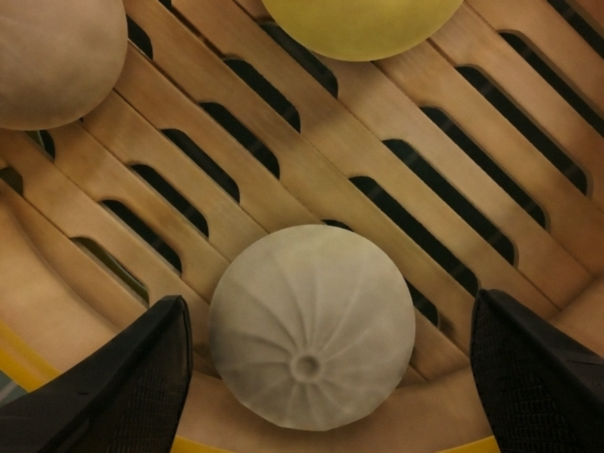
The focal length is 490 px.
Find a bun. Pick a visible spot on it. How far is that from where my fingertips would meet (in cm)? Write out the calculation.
Where the fingertips would meet: at (329, 324), depth ≈ 11.9 cm
Bun: at (279, 341), depth ≈ 10.3 cm
Forward = object depth - fingertip depth = 10.3 - 11.9 = -1.6 cm
Right of the fingertips ≈ -1.1 cm
Down from the fingertips ≈ 0.0 cm
Straight-line distance = sqrt(forward^2 + right^2 + down^2) = sqrt((-1.6)^2 + (-1.1)^2 + 0.0^2) = 1.9 cm
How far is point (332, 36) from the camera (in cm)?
10.8
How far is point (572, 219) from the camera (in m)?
0.137
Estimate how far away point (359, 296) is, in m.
0.106
